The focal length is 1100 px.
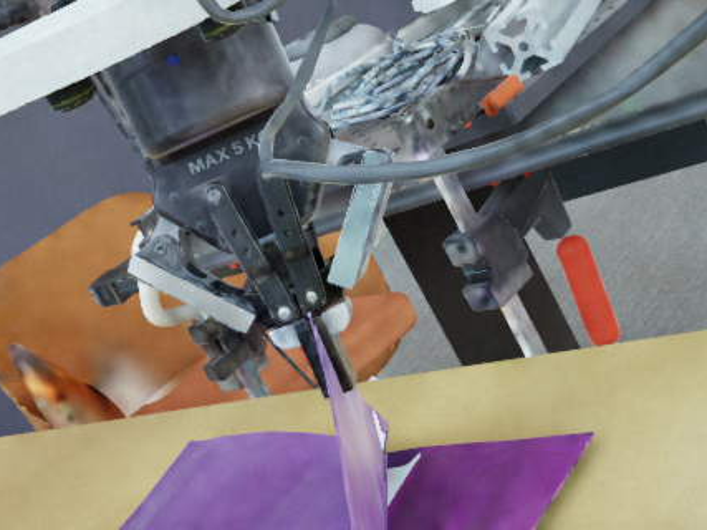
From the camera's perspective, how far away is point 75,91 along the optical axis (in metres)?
0.404

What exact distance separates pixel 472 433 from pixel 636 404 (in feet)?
0.307

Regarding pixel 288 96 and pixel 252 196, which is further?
pixel 252 196

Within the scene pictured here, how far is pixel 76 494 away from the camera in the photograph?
0.805 metres

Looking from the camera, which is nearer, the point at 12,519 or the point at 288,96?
the point at 288,96

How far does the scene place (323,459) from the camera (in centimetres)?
58.6

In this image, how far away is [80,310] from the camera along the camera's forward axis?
2.060m

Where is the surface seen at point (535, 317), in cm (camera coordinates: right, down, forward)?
(13.5, 3.9, 82.2)

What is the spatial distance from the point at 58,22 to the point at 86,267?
1.762 metres

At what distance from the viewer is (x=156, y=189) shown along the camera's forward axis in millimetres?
480

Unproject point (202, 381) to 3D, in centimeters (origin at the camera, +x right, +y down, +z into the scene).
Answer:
(-26.9, 20.8, 196.5)

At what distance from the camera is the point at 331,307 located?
48.3 cm

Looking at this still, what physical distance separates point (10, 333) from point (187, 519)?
1.476 meters

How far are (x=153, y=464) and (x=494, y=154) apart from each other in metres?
0.556

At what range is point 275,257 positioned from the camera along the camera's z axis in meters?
0.489

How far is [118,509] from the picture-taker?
0.734 metres

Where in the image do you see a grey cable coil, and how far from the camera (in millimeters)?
(421, 50), 944 millimeters

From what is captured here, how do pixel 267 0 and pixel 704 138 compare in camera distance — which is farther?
pixel 704 138
